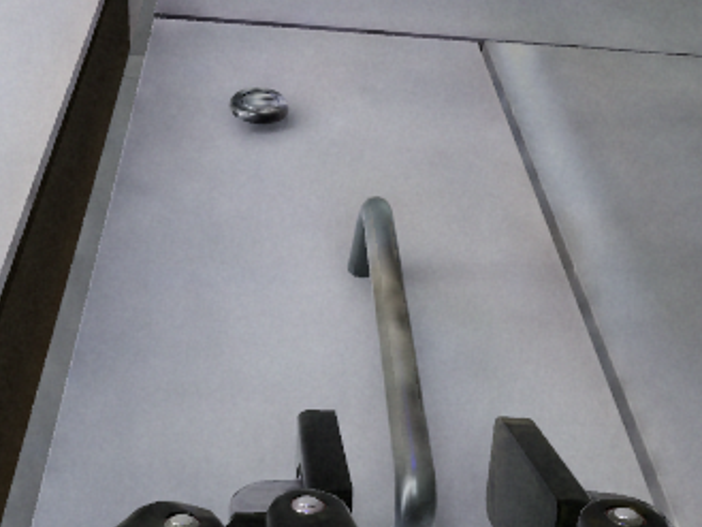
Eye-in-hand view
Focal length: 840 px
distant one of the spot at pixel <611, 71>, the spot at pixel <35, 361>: spot at pixel <611, 71>
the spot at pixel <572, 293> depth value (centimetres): 25.8
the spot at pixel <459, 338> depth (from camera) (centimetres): 23.5
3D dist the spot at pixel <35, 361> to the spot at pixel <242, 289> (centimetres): 6.2
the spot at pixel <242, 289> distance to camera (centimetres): 23.7
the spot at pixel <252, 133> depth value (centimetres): 30.1
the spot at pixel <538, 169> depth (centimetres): 30.7
